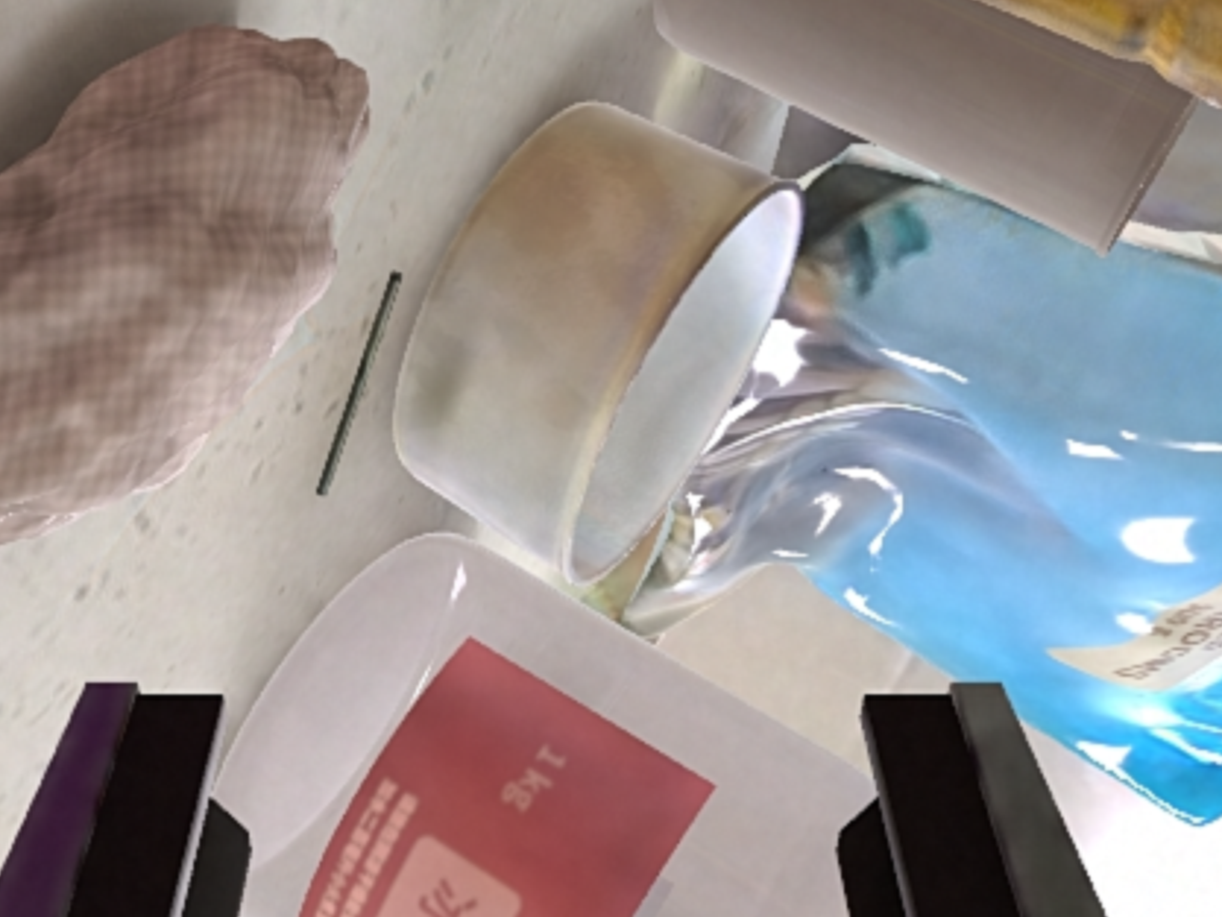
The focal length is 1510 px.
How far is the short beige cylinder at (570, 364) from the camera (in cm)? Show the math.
Actual size ~ 11.0 cm
Edges: (490, 526), (685, 136)
Size in pixels = sqrt((685 - 490)**2 + (526 - 136)**2) = 436 px
Distance = focal length * actual size / size in pixels = 1510 * 11.0 / 436 = 38.1 cm
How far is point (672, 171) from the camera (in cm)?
36.6
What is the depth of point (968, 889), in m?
0.112
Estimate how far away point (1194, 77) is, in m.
0.279
